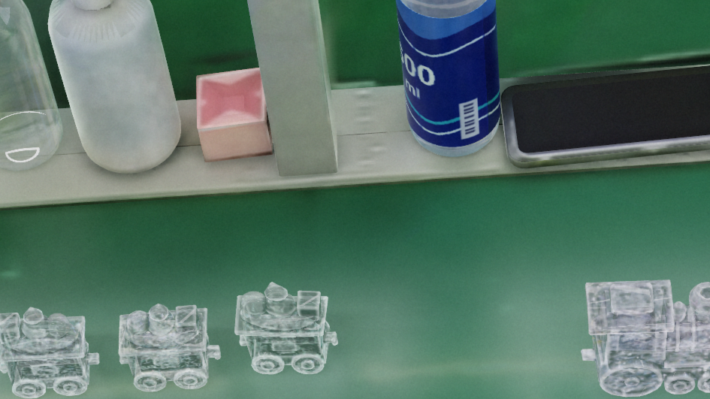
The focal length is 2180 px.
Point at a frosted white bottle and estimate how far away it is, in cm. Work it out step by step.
Pixel: (139, 98)
Opposite edges: (64, 87), (166, 62)
Size in pixels = √((166 − 64)² + (87 − 62)²) = 105 px
Real size ≈ 6.9 cm
Distance = focal length × real size ÷ size in pixels = 2180 × 6.9 ÷ 105 = 143.3 cm
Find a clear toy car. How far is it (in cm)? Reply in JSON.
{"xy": [155, 355], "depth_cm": 138.3}
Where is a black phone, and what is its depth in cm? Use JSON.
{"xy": [584, 110], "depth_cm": 151.6}
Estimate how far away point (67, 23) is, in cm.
140.0
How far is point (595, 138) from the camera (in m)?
1.502
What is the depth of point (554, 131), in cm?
150.7
